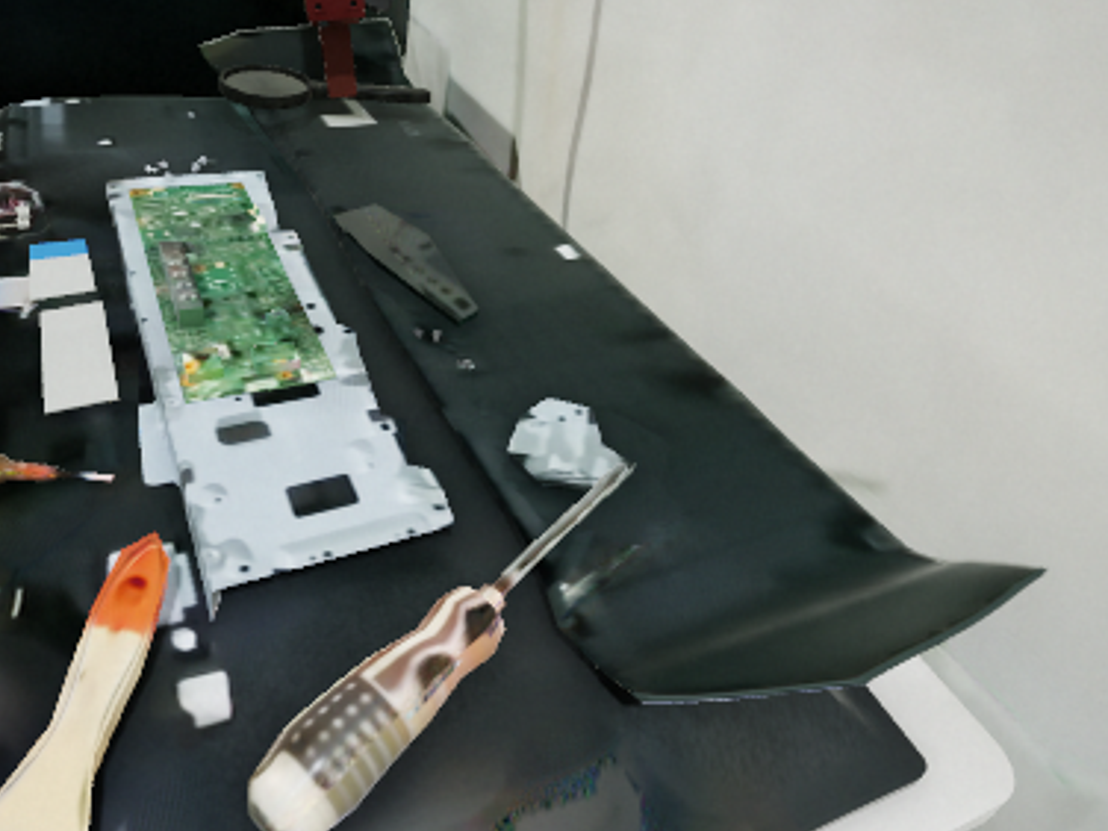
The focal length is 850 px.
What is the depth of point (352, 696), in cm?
28.8
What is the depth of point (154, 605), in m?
0.311
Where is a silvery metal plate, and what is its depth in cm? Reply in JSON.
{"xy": [352, 472], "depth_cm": 39.9}
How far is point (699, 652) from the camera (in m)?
0.333
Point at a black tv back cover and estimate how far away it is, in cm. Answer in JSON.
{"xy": [800, 590], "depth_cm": 38.0}
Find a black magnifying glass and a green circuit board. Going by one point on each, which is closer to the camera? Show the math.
Black magnifying glass: at (254, 92), depth ≈ 69.9 cm
Green circuit board: at (216, 287), depth ≈ 50.6 cm
Depths: 50.6 < 69.9
Answer: green circuit board
